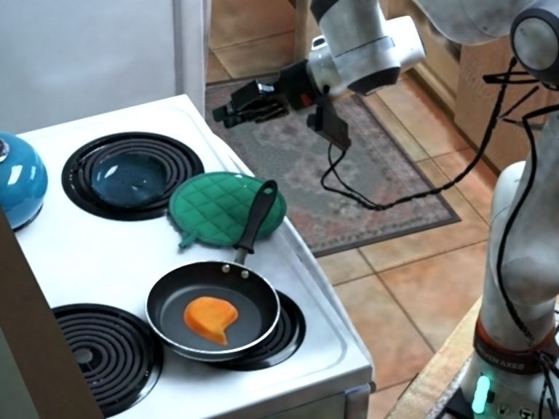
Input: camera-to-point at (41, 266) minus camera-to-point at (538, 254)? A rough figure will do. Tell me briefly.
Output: The gap is 34 centimetres.
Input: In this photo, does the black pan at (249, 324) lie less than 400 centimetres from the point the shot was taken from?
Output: Yes.
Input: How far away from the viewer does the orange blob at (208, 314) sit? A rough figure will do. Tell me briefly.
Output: It's about 230 centimetres away.
